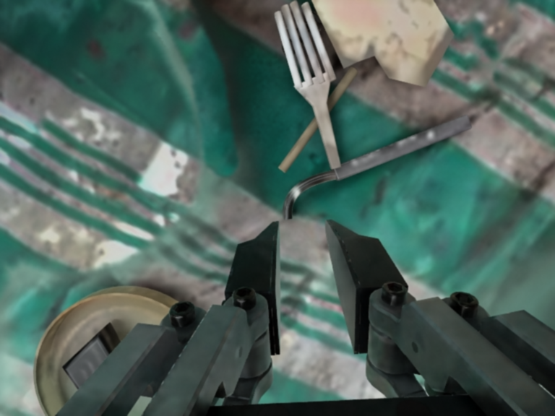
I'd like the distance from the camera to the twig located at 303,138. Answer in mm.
About 192 millimeters.
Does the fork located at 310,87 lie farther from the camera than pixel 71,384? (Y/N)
N
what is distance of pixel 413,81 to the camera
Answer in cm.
Pixel 413,81 sits about 19.1 centimeters away.
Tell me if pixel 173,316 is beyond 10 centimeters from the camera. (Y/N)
N
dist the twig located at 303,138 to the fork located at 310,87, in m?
That's roughly 0.029 meters.
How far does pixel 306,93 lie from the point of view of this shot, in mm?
Depth: 182 millimeters.
